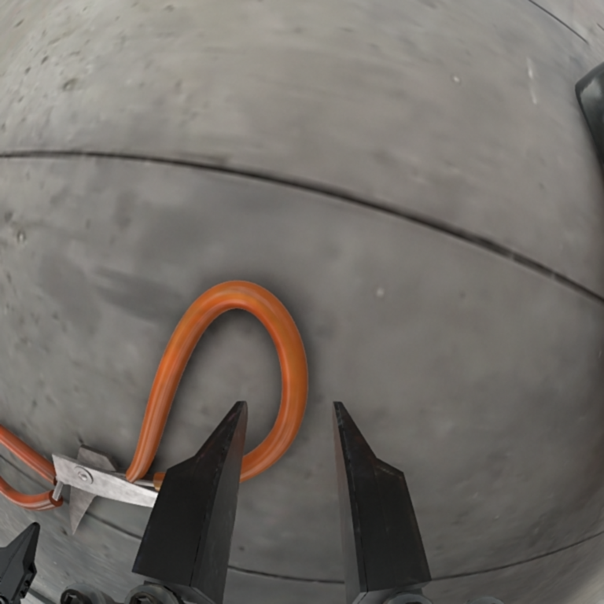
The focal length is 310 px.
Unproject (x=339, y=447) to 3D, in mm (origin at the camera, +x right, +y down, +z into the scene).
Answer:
(9, 37, 71)

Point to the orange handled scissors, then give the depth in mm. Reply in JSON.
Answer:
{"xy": [107, 476], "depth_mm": 100}

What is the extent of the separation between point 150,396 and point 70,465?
0.227 ft

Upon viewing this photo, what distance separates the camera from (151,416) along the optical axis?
97mm

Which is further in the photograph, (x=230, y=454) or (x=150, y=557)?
(x=230, y=454)

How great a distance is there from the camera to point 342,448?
66mm

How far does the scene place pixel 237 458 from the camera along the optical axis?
7.2 cm

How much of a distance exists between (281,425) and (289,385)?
15 mm

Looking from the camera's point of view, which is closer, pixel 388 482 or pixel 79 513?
pixel 388 482

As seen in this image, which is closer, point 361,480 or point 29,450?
point 361,480

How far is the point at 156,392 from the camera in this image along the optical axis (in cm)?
9.5

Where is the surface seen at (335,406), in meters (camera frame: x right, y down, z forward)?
(0.010, 0.030, 0.085)

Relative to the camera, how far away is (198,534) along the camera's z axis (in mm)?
42

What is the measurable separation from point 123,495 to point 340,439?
0.111 meters

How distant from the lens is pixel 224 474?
0.194 feet

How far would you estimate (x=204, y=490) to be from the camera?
52mm

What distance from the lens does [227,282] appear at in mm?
93

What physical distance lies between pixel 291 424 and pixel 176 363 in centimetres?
4.3
